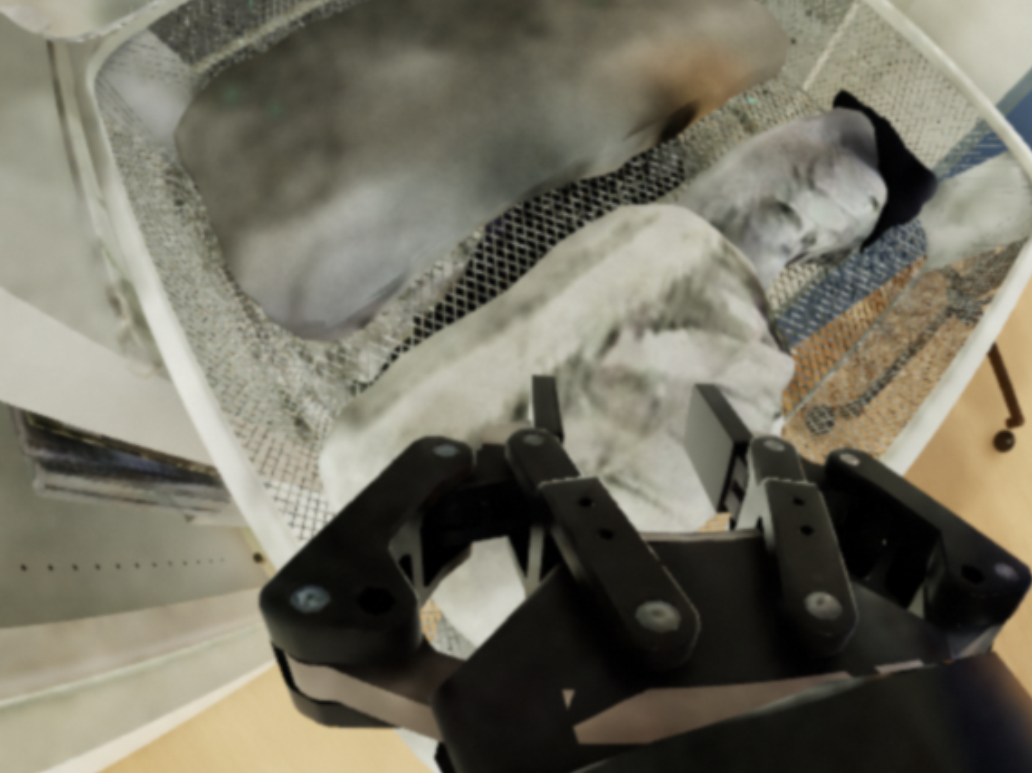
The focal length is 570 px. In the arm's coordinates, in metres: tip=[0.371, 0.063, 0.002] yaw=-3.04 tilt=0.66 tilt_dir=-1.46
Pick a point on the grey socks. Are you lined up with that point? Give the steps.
Grey socks: pixel (826, 171)
Going straight down, the gripper lands at: (600, 429)
Error right in the picture ~ 0.130 m
Error up in the picture ~ 0.147 m
Picture right, in the arm's axes = (cos(yaw), sin(yaw)) = (cos(-3.04), sin(-3.04)) = (-0.995, -0.101)
Picture up, in the arm's axes = (-sin(yaw), cos(yaw)) = (0.101, -0.995)
Move = error right * picture right + error up * picture up = 0.130 * (-0.995, -0.101) + 0.147 * (0.101, -0.995) = (-0.115, -0.159) m
Goal = tip + move = (0.371, 0.063) + (-0.115, -0.159) = (0.256, -0.096) m
Length of the move = sqrt((-0.115)**2 + (-0.159)**2) = 0.196 m
Lined up (within 0.02 m)? 0.196 >= 0.02, so no
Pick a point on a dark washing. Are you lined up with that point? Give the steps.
Dark washing: pixel (525, 113)
Going straight down, the gripper lands at: (600, 429)
Error right in the picture ~ -0.034 m
Error up in the picture ~ 0.164 m
Picture right, in the arm's axes = (cos(yaw), sin(yaw)) = (cos(-3.04), sin(-3.04)) = (-0.995, -0.101)
Picture up, in the arm's axes = (-sin(yaw), cos(yaw)) = (0.101, -0.995)
Move = error right * picture right + error up * picture up = -0.034 * (-0.995, -0.101) + 0.164 * (0.101, -0.995) = (0.050, -0.160) m
Goal = tip + move = (0.371, 0.063) + (0.050, -0.160) = (0.421, -0.097) m
Length of the move = sqrt(0.050**2 + (-0.160)**2) = 0.168 m
Lined up (within 0.02 m)? 0.168 >= 0.02, so no
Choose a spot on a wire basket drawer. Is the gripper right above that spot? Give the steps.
Wire basket drawer: pixel (980, 223)
Going straight down, the gripper lands at: (600, 429)
Error right in the picture ~ 0.265 m
Error up in the picture ~ 0.144 m
Picture right, in the arm's axes = (cos(yaw), sin(yaw)) = (cos(-3.04), sin(-3.04)) = (-0.995, -0.101)
Picture up, in the arm's axes = (-sin(yaw), cos(yaw)) = (0.101, -0.995)
Move = error right * picture right + error up * picture up = 0.265 * (-0.995, -0.101) + 0.144 * (0.101, -0.995) = (-0.249, -0.170) m
Goal = tip + move = (0.371, 0.063) + (-0.249, -0.170) = (0.122, -0.107) m
Length of the move = sqrt((-0.249)**2 + (-0.170)**2) = 0.301 m
Lined up (within 0.02 m)? 0.301 >= 0.02, so no
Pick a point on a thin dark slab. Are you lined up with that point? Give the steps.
Thin dark slab: pixel (38, 449)
Going straight down, the gripper lands at: (600, 429)
Error right in the picture ~ -0.304 m
Error up in the picture ~ -0.028 m
Picture right, in the arm's axes = (cos(yaw), sin(yaw)) = (cos(-3.04), sin(-3.04)) = (-0.995, -0.101)
Picture up, in the arm's axes = (-sin(yaw), cos(yaw)) = (0.101, -0.995)
Move = error right * picture right + error up * picture up = -0.304 * (-0.995, -0.101) + (-0.028) * (0.101, -0.995) = (0.300, 0.059) m
Goal = tip + move = (0.371, 0.063) + (0.300, 0.059) = (0.671, 0.122) m
Length of the move = sqrt(0.300**2 + 0.059**2) = 0.306 m
Lined up (within 0.02 m)? 0.306 >= 0.02, so no
